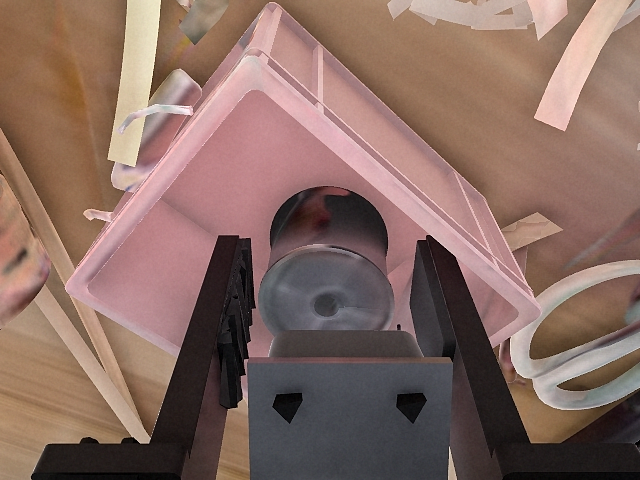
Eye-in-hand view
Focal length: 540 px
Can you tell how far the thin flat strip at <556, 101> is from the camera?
6.1 in.
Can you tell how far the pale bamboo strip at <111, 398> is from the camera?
10.4 in.
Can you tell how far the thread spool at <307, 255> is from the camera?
6.9 in.
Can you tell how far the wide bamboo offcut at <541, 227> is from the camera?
8.3 in.
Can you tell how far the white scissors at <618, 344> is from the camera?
9.5 in.
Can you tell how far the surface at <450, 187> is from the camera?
7.5 in.
